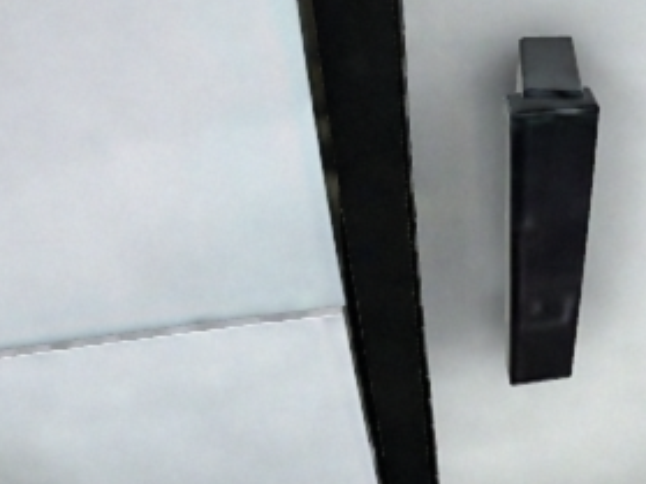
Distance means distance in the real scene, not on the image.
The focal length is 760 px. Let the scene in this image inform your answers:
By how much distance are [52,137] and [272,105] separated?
5.2cm

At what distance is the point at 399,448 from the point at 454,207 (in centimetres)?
11.2

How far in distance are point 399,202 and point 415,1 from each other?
0.05 m

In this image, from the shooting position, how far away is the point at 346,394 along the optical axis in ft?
0.79

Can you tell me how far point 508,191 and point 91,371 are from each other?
0.471ft

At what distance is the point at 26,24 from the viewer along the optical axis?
0.493 ft

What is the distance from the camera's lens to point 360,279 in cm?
20.3

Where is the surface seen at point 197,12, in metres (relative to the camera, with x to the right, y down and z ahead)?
(-0.026, -0.047, 0.151)

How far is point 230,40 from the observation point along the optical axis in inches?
6.14

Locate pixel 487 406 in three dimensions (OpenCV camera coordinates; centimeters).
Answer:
(5.4, 5.5, 24.5)

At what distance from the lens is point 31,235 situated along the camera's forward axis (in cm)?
19.1

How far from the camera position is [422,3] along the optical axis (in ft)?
0.49

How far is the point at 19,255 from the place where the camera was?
19.5 cm

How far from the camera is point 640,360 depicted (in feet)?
0.76

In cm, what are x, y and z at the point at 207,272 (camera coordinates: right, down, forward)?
(-3.1, 0.8, 20.2)

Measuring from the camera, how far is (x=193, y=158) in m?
0.18
